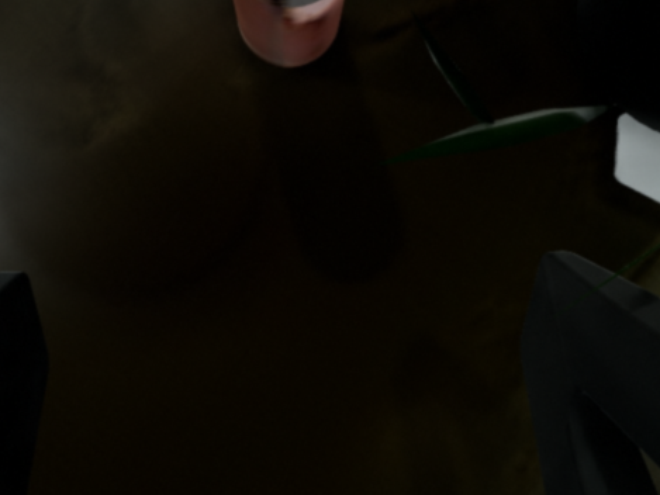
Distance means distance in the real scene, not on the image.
- Distance (the spot at x=18, y=256, the spot at x=106, y=478): 5.9 cm.
- the spot at x=351, y=315 depth estimate: 18.7 cm.
- the spot at x=89, y=23 depth value: 18.5 cm.
- measured depth of the spot at x=96, y=90: 18.5 cm.
- the spot at x=106, y=478 camera range: 18.3 cm.
- range to the spot at x=239, y=263: 18.6 cm.
